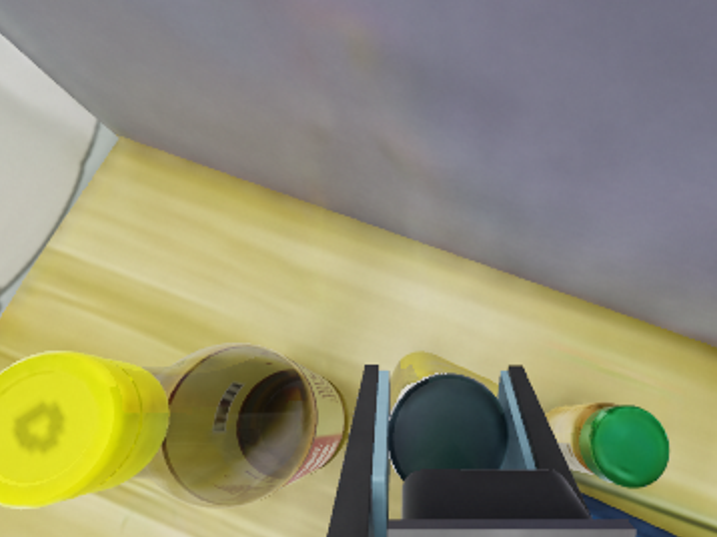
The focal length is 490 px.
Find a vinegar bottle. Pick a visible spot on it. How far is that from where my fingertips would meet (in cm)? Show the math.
Where the fingertips would meet: at (442, 407), depth ≈ 14.9 cm
Vinegar bottle: at (215, 423), depth ≈ 13.5 cm
Ahead = object depth - fingertip depth = 13.5 - 14.9 = -1.4 cm
Right of the fingertips ≈ -6.3 cm
Down from the fingertips ≈ 0.1 cm
Straight-line distance = √(ahead² + right² + down²) = √((-1.4)² + (-6.3)² + 0.1²) = 6.5 cm
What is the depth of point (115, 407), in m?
0.092
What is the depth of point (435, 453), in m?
0.125
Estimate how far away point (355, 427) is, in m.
0.121
